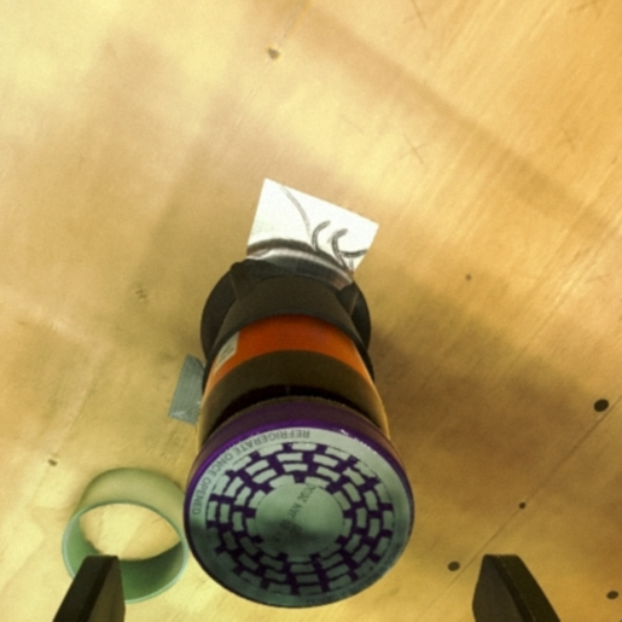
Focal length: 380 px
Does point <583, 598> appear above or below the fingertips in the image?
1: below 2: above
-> 1
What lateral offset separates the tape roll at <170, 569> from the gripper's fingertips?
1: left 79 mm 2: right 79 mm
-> 1
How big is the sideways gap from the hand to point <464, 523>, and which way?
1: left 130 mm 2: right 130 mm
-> 2
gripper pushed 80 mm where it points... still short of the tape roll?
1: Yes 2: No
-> 1
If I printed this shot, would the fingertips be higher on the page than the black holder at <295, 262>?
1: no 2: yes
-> 1
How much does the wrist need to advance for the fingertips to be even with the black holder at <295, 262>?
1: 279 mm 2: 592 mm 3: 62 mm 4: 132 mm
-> 4
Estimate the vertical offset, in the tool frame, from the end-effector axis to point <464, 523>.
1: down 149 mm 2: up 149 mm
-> 1
